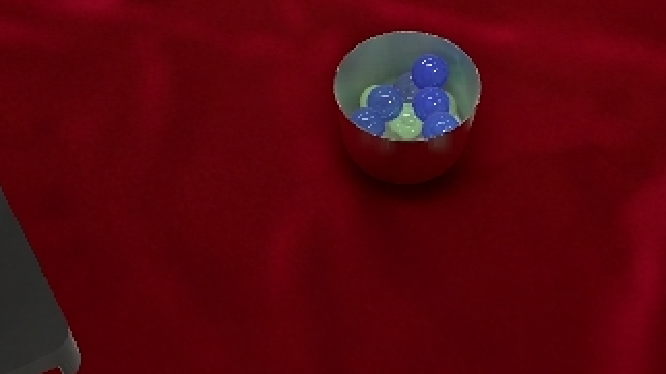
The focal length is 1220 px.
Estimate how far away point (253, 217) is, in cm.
44.7
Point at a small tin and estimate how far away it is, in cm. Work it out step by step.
Location: (365, 65)
Edge pixels: (406, 31), (406, 183)
Apparent size = 183 - 31 = 152 px
Actual size ≈ 5.7 cm
Depth = focal length · actual size / apparent size = 1220 · 5.7 / 152 = 45.8 cm
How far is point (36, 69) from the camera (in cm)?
48.9
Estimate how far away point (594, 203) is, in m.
0.444
